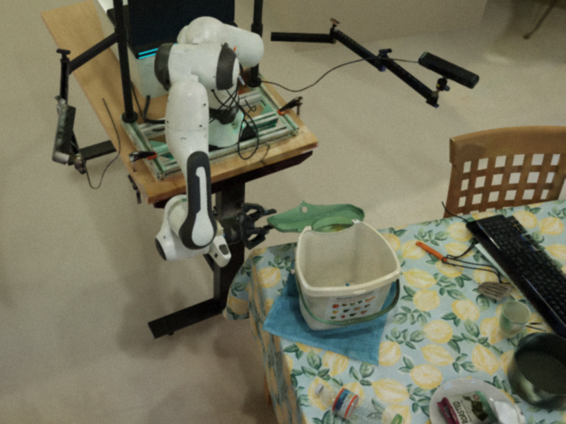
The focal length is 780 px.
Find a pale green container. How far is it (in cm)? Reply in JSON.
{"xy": [511, 317], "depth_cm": 210.7}
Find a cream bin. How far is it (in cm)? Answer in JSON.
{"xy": [354, 260], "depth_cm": 216.5}
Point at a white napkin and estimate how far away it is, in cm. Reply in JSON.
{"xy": [509, 416], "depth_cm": 191.1}
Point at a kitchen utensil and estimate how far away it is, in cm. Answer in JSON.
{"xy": [486, 284], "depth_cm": 222.1}
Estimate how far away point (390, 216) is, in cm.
344.0
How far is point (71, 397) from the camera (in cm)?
281.9
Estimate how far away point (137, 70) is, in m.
2.590
